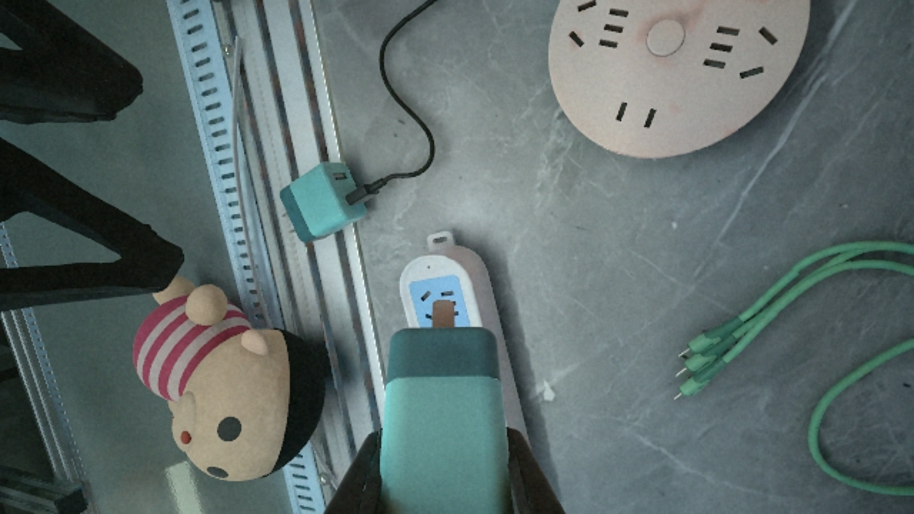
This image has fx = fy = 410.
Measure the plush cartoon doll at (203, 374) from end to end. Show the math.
Actual size: about 14.7 cm
Opposite edges: (137, 334), (309, 439)
Size in the image = sqrt((309 - 137)^2 + (439 - 334)^2) = 202 px
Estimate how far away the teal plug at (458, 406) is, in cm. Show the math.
Actual size: about 2.5 cm
Opposite edges: (384, 406), (504, 406)
Size in the image = 504 - 384 = 120 px
Distance = focal length * actual size / size in the image = 410 * 2.5 / 120 = 8.5 cm
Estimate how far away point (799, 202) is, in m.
0.20
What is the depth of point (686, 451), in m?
0.24
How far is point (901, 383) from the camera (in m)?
0.20
